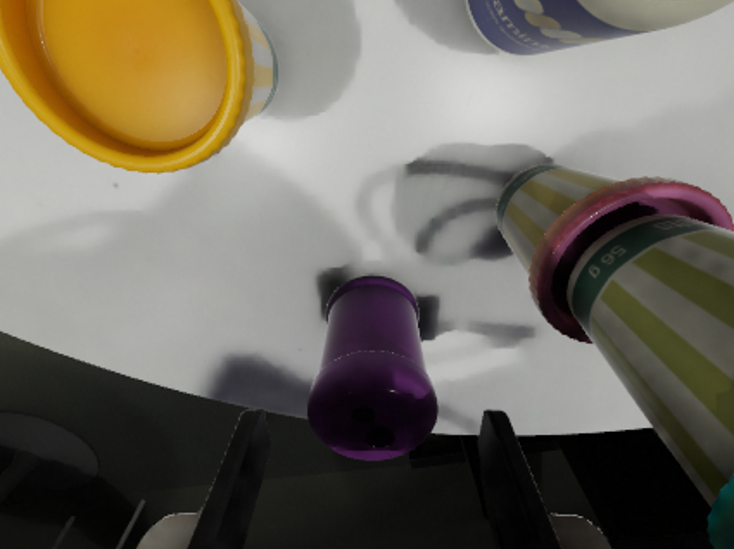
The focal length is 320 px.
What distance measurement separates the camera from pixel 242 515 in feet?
0.318

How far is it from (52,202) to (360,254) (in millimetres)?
133

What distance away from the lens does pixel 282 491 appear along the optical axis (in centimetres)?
162.6

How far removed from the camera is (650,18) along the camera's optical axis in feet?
0.164

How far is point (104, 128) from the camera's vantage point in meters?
0.073

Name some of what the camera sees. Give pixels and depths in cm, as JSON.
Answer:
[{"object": "purple plastic container", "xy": [382, 302], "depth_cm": 13.8}]

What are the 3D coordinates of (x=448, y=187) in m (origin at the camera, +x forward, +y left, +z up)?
(0.129, -0.034, 0.039)

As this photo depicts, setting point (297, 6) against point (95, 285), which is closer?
point (297, 6)

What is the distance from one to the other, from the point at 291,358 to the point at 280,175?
101 millimetres

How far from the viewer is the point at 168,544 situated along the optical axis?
0.083 m

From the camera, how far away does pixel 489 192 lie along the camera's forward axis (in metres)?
0.130

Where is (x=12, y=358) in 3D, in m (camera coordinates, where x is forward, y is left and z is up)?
(1.216, 1.258, -0.274)

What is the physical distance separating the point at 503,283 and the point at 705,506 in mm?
312

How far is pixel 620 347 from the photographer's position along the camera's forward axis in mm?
66

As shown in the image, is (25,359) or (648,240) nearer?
(648,240)

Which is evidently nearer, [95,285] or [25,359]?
[95,285]

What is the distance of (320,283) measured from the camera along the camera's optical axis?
0.513ft

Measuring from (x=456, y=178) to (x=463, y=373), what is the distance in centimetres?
11.3
